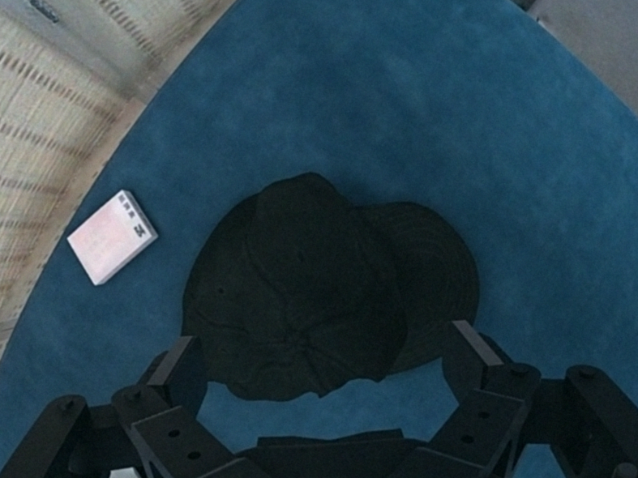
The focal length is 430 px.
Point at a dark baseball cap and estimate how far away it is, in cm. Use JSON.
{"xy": [300, 277], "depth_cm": 24.1}
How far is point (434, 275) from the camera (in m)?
0.337
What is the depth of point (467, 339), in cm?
12.7
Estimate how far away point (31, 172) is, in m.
0.426
